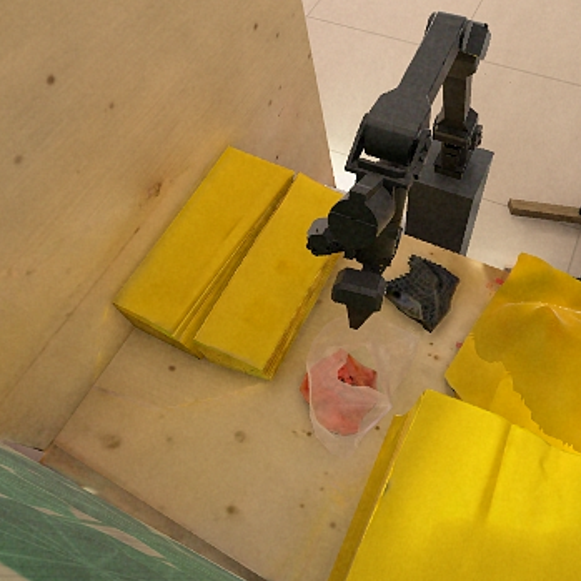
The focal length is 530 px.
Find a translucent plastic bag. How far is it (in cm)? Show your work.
Location: (378, 338)
Edge pixels: (321, 442), (379, 314)
Apparent span = √((379 - 321)² + (442 - 314)²) = 141 px
Physical span ≈ 22.1 cm
Distance = focal length · physical span / apparent span = 530 · 22.1 / 141 = 83.1 cm
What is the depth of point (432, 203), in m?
1.13
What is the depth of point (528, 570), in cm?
56.4
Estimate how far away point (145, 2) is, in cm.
74.7
